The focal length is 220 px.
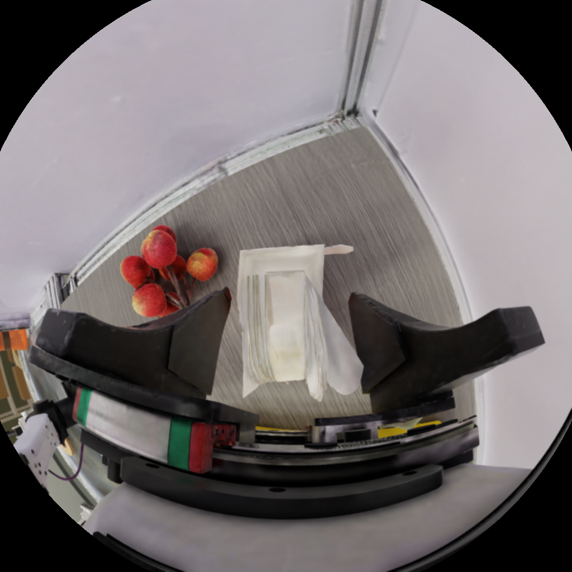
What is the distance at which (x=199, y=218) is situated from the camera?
0.916 ft

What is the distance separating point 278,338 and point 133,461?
13.6 cm

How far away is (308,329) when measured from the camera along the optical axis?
0.15 meters

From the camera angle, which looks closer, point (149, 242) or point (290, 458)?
point (290, 458)

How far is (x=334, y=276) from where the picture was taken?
0.862ft

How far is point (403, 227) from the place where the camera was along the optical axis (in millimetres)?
256

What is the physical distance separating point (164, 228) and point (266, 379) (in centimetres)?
20.8

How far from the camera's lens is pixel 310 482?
2.3 cm

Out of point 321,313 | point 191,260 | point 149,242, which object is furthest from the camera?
point 191,260

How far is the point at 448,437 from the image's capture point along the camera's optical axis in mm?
24

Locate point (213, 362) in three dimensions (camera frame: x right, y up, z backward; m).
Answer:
(-0.044, -0.047, -0.122)

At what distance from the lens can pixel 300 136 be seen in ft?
0.94

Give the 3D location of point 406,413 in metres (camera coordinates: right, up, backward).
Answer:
(0.045, -0.047, -0.062)

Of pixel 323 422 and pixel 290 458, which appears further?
pixel 323 422

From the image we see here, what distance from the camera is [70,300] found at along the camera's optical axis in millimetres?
304

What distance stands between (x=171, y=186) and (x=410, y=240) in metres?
0.40

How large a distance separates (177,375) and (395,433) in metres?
0.30

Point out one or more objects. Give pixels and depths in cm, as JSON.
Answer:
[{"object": "beige coffee filters", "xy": [276, 332], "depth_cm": 15.4}]
